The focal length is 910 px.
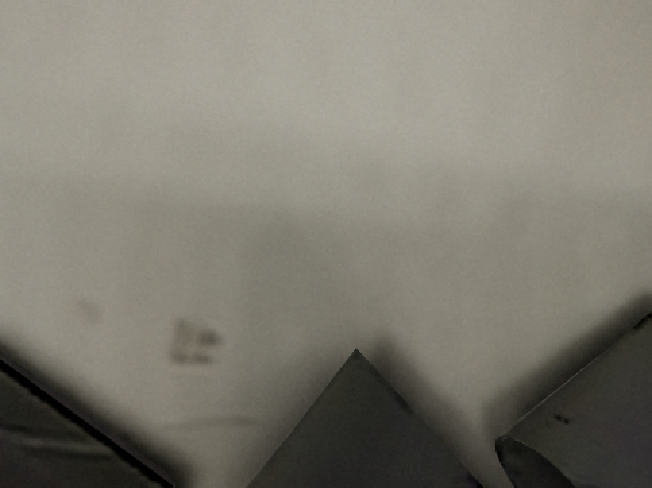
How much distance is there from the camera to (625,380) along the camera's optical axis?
15.1cm

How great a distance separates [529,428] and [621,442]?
15 mm

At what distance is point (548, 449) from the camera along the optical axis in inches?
5.85

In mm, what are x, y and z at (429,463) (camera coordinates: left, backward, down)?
(-18, -156, 38)

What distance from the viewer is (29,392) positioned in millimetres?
159

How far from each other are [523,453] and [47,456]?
8.5 centimetres

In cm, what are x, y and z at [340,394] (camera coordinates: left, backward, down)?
(-0.3, -15.4, 2.6)

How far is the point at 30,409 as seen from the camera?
6.28 inches

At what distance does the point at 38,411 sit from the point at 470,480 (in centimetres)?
7.7

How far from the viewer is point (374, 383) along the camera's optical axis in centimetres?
15.6

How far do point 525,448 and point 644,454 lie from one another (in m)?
0.021

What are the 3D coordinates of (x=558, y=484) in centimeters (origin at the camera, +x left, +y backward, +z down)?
(-4.2, -16.3, 4.3)

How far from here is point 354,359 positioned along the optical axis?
157mm

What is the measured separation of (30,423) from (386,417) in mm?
63

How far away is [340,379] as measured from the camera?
155 millimetres

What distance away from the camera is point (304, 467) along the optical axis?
0.149 metres

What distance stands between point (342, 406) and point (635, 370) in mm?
50

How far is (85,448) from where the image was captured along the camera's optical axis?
0.160 m
